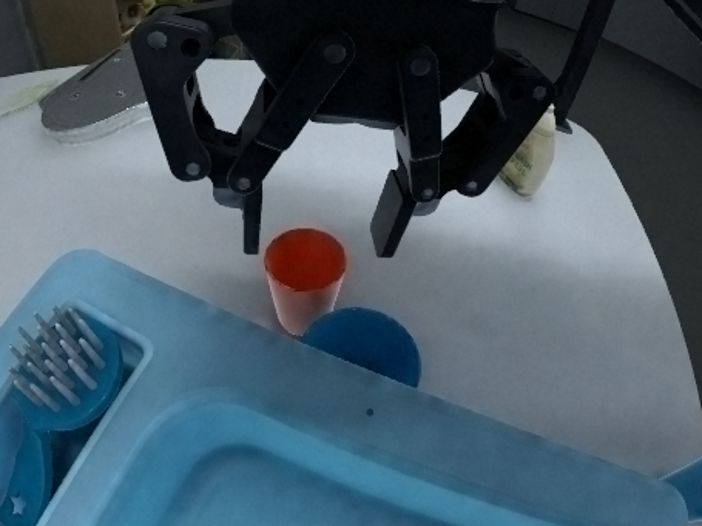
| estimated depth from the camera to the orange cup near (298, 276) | 23.2 cm. |
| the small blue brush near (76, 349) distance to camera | 10.0 cm. |
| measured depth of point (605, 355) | 24.0 cm. |
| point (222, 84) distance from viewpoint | 40.8 cm. |
